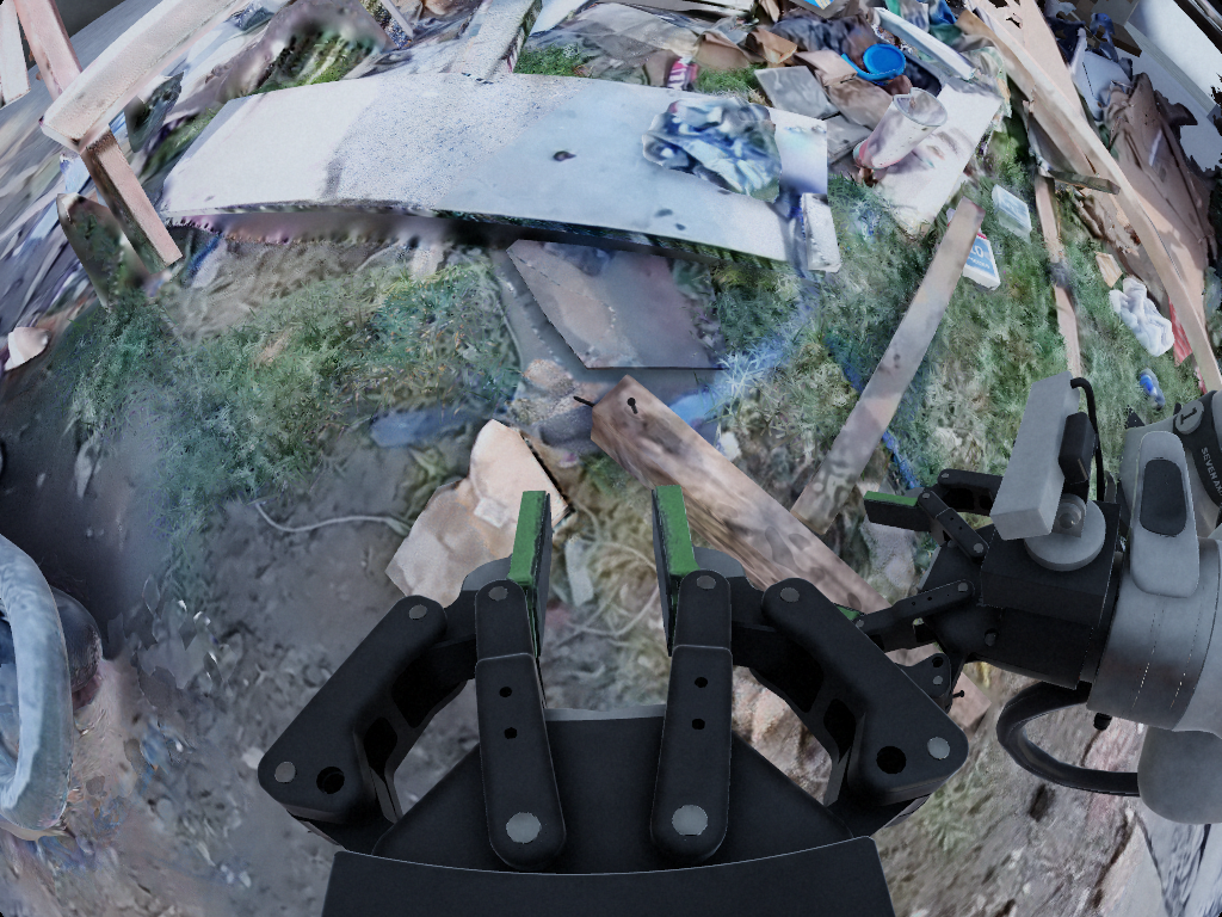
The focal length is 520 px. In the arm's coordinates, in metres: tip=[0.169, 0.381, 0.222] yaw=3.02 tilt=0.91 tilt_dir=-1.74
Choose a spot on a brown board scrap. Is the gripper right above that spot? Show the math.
Brown board scrap: at (623, 305)
Where the gripper would land: (593, 593)
Offset right in the image ~ 0.035 m
Offset up in the image ~ 0.236 m
Image right, in the arm's axes = (cos(yaw), sin(yaw)) = (cos(3.02), sin(3.02)) = (-0.993, 0.121)
Image up, in the arm's axes = (-sin(yaw), cos(yaw)) = (-0.121, -0.993)
Move = offset right * image right + offset up * image up = 0.035 * (-0.993, 0.121) + 0.236 * (-0.121, -0.993) = (-0.063, -0.230) m
Goal = tip + move = (0.169, 0.381) + (-0.063, -0.230) = (0.106, 0.151) m
Length of the move = sqrt((-0.063)**2 + (-0.230)**2) = 0.238 m
Lined up (within 0.02 m)? 0.238 >= 0.02, so no
